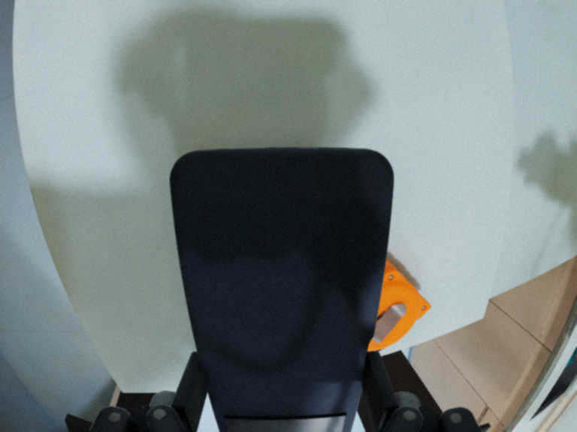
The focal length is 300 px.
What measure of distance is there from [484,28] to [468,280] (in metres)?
0.232

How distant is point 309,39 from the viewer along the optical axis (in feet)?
0.532

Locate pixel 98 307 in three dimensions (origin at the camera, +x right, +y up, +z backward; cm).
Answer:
(-15.2, -7.4, -19.5)

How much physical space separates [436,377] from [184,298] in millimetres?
1449

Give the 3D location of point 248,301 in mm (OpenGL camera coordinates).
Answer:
(-15, -33, -110)

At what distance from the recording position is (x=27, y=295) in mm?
1029

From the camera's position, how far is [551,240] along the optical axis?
297 millimetres

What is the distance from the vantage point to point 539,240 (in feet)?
0.951

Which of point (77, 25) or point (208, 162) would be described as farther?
point (77, 25)

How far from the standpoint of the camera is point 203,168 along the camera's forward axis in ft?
0.310

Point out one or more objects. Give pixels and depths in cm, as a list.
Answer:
- black phone (253,293): 10.9 cm
- cabinet door (520,355): 65.2 cm

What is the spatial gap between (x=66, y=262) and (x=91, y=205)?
56 mm

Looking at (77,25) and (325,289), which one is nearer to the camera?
(325,289)

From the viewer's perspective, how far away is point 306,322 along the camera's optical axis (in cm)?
11.3

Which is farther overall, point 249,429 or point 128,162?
point 128,162

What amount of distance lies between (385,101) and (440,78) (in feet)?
0.175

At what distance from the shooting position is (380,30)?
6.52 inches

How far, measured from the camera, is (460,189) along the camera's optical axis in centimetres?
21.3
